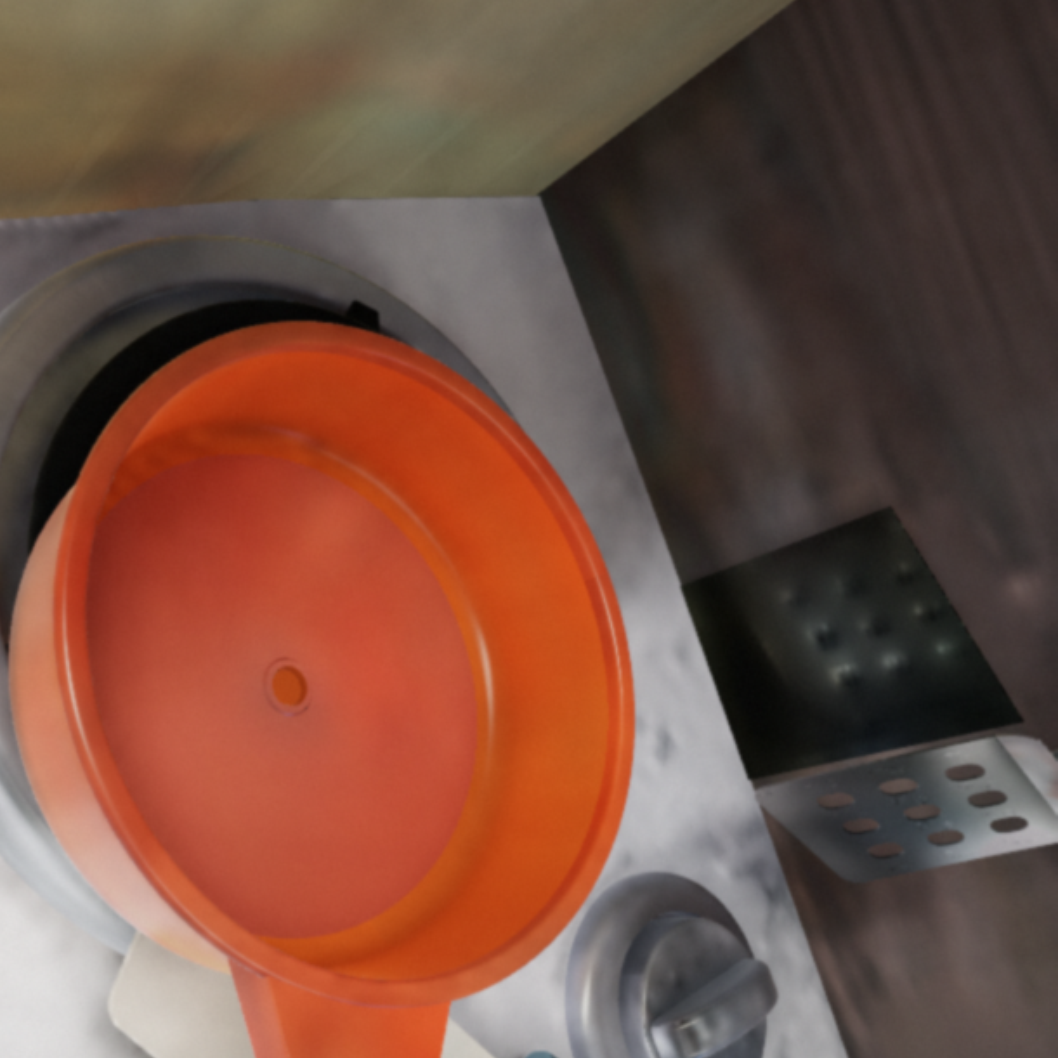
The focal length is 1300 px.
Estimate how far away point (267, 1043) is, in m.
0.149
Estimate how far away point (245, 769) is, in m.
0.182
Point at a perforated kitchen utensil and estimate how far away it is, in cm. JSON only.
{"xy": [810, 821], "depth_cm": 21.3}
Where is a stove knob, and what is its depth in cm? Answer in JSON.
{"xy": [670, 992], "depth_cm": 25.2}
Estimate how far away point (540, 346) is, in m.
0.293
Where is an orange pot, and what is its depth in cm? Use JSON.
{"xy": [420, 651], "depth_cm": 20.6}
